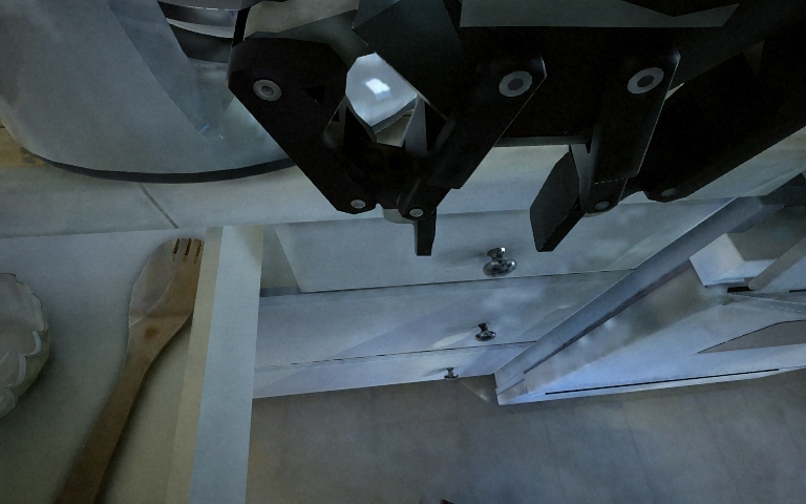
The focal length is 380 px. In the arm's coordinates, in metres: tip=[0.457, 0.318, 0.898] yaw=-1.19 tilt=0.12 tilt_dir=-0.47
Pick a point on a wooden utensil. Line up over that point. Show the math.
Wooden utensil: pixel (163, 291)
Spot straight below the gripper: (393, 416)
Offset right in the image ≈ -0.243 m
Offset up in the image ≈ 0.054 m
Image right, in the arm's axes = (cos(yaw), sin(yaw)) = (cos(-1.19), sin(-1.19)) = (0.372, -0.928)
Image up, in the arm's axes = (-sin(yaw), cos(yaw)) = (0.928, 0.372)
Move = offset right × image right + offset up × image up = -0.243 × (0.372, -0.928) + 0.054 × (0.928, 0.372) = (-0.040, 0.246) m
Target = tip + move = (0.457, 0.318) + (-0.040, 0.246) = (0.417, 0.564) m
Length of the move = √((-0.040)² + 0.246²) = 0.249 m
Lined up before moving (within 0.02 m)? 0.249 ≥ 0.02, so no
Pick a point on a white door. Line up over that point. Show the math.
White door: pixel (693, 320)
Spot straight below the gripper: (393, 416)
Offset right in the image ≈ 0.298 m
Offset up in the image ≈ 0.031 m
Image right, in the arm's axes = (cos(yaw), sin(yaw)) = (cos(-1.19), sin(-1.19)) = (0.372, -0.928)
Image up, in the arm's axes = (-sin(yaw), cos(yaw)) = (0.928, 0.372)
Move = offset right × image right + offset up × image up = 0.298 × (0.372, -0.928) + 0.031 × (0.928, 0.372) = (0.140, -0.265) m
Target = tip + move = (0.457, 0.318) + (0.140, -0.265) = (0.597, 0.053) m
Length of the move = √(0.140² + (-0.265)²) = 0.300 m
Lined up before moving (within 0.02 m)? 0.300 ≥ 0.02, so no
